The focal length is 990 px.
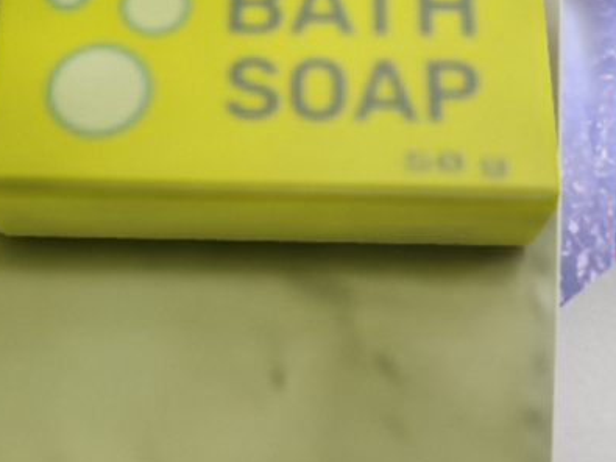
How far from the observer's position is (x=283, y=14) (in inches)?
4.80

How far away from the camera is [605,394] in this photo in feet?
2.372

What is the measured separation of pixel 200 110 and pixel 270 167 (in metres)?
0.011

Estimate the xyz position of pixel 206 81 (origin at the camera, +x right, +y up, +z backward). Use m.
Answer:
(-0.012, 0.018, -0.118)

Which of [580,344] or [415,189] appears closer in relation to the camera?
[415,189]

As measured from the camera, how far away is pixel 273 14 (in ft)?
0.399

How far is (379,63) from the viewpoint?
120 mm

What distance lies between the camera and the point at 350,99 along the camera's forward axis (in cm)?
11.8

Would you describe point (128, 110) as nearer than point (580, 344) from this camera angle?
Yes

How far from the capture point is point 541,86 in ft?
0.391

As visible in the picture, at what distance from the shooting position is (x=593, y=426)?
0.714m

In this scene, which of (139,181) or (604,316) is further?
(604,316)

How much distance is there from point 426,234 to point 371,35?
25 mm

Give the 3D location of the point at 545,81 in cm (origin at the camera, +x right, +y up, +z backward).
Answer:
(2.8, 1.8, -12.0)

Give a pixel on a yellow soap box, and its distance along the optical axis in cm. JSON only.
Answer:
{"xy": [438, 49], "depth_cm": 12.1}

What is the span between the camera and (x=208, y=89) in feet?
0.385
